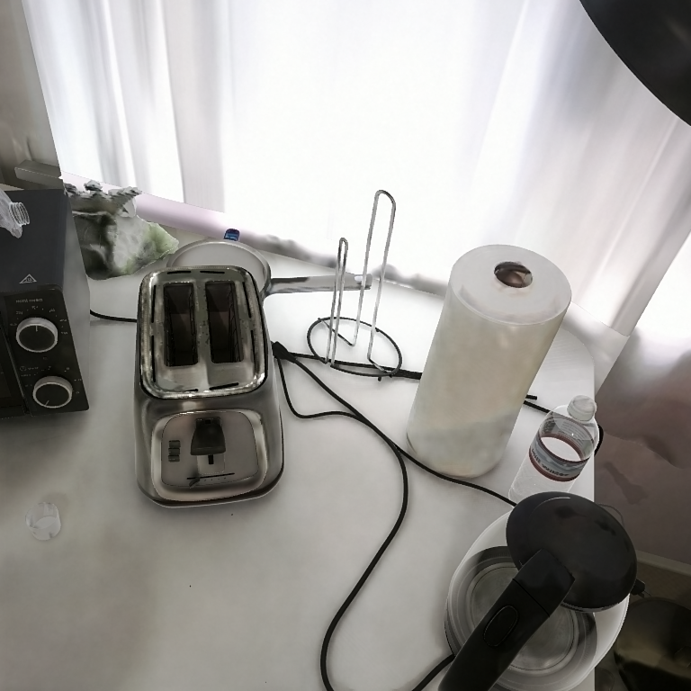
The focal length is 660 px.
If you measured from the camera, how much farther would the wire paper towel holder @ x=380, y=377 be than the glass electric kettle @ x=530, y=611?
About 427 millimeters.

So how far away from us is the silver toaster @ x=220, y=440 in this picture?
About 689 millimeters.

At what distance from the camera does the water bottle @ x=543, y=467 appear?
About 750 millimeters.

